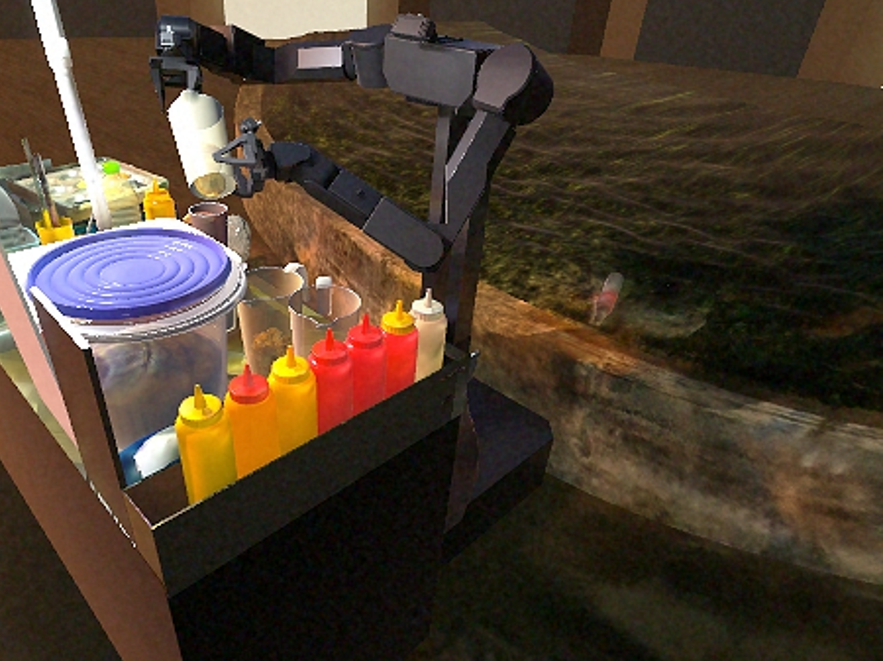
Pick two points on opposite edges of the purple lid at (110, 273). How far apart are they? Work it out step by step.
Real span ≈ 26.0 cm
Edge pixels: (27, 273), (229, 273)
Apparent span = 229 − 27 = 202 px
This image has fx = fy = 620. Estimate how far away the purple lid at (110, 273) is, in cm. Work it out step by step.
Depth = focal length × real span / apparent span = 620 × 26.0 / 202 = 79.8 cm
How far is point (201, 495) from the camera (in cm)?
70.9
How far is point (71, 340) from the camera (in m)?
0.607
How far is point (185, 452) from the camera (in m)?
0.677
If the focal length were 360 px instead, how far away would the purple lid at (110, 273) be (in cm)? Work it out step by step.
Depth = focal length × real span / apparent span = 360 × 26.0 / 202 = 46.3 cm
